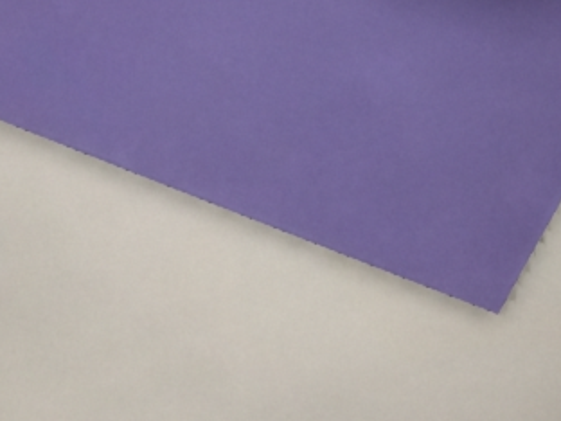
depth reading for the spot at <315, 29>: 375 mm
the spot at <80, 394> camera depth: 423 mm
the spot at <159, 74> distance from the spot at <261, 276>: 69 mm
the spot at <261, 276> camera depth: 407 mm
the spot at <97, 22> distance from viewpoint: 373 mm
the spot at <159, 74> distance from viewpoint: 379 mm
